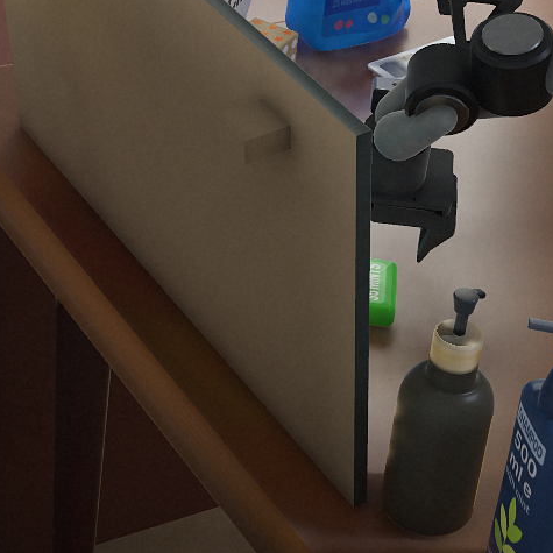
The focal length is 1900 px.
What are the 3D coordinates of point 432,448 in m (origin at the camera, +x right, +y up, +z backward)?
(0.113, -0.125, -1.379)

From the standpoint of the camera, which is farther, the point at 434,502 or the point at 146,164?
the point at 146,164

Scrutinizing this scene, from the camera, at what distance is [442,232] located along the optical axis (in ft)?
5.120

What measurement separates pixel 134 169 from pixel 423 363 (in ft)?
1.170

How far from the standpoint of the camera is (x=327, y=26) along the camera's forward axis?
2.030 m

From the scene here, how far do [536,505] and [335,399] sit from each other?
180 millimetres

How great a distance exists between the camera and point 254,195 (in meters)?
1.413

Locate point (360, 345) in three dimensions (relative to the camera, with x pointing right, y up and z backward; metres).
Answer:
(0.060, -0.049, -1.350)

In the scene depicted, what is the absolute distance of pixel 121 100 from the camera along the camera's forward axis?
1.591 metres

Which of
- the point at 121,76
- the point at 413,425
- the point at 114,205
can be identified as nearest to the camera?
the point at 413,425

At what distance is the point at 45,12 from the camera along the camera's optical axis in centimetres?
168.2

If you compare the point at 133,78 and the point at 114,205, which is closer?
the point at 133,78

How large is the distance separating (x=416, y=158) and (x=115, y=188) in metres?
0.302

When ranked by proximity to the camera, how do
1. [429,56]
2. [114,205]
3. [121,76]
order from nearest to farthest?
1. [429,56]
2. [121,76]
3. [114,205]

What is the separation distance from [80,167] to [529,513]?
2.011 ft

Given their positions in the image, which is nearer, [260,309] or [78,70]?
[260,309]

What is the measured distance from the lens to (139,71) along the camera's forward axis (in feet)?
5.030

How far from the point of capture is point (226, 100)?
4.590 ft

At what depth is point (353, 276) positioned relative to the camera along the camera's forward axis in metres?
1.310

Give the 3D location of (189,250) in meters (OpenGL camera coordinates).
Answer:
(-0.072, 0.021, -1.572)

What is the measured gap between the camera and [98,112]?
1.651 meters

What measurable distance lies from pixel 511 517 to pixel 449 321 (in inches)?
5.76

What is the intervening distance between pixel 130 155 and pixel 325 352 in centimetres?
31.4
